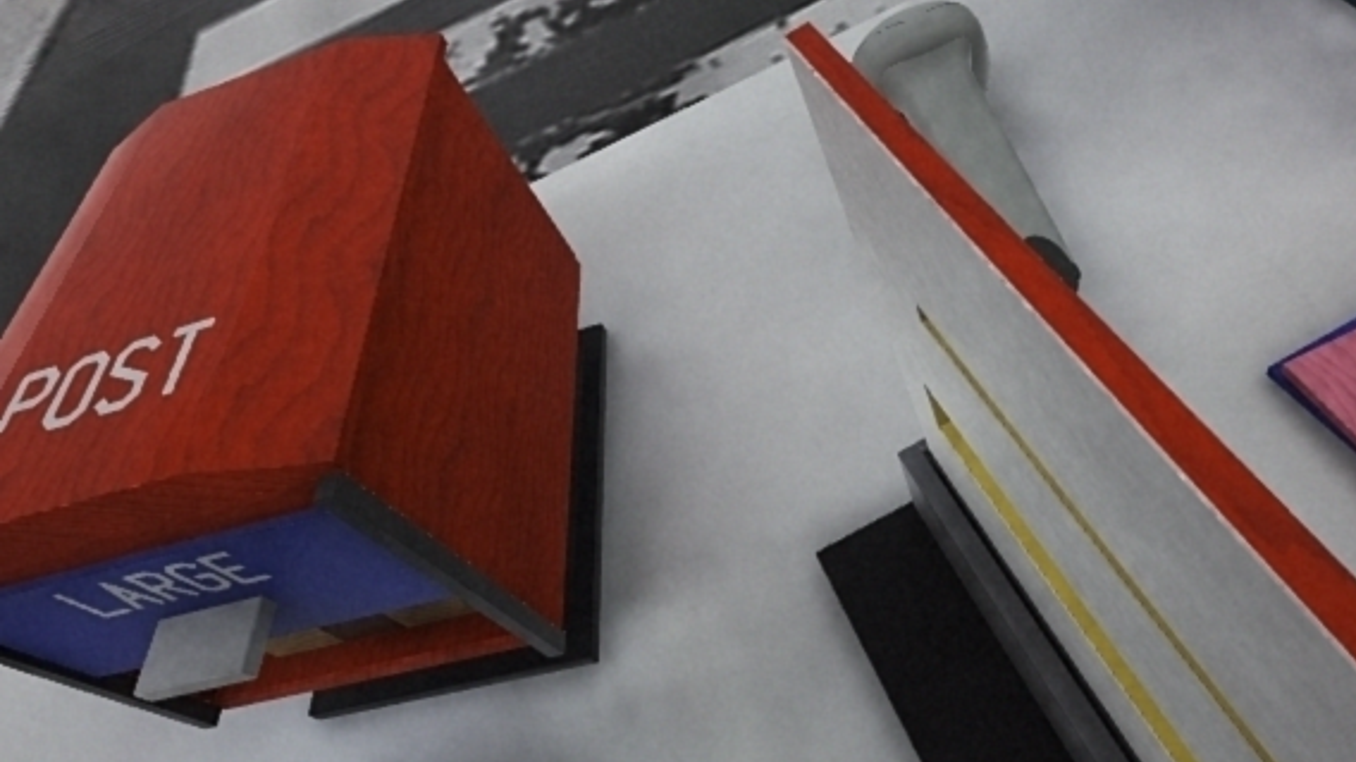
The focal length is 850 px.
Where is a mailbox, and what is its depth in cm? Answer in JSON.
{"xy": [359, 395], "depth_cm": 21.7}
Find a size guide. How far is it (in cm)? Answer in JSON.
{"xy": [1297, 736], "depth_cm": 10.0}
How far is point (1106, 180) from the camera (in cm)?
40.3
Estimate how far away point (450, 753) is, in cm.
33.3
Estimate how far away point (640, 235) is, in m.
0.48
